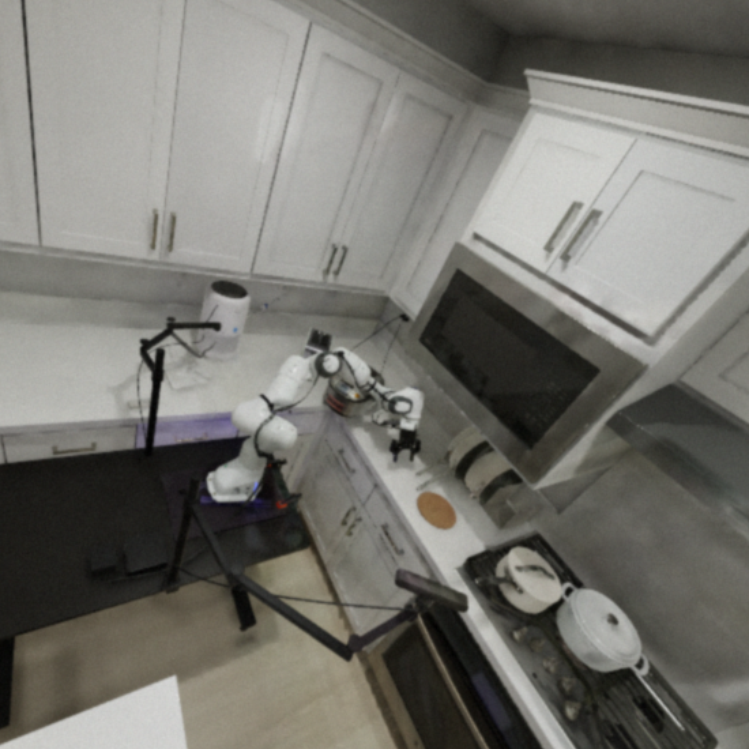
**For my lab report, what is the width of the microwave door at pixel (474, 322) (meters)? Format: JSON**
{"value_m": 0.32}

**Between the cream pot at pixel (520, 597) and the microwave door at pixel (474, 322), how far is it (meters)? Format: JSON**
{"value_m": 0.98}

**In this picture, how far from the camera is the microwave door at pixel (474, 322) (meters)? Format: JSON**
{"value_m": 1.42}

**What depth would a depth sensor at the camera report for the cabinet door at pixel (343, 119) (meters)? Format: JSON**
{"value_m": 1.53}

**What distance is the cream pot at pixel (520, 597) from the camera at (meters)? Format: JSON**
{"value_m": 1.38}

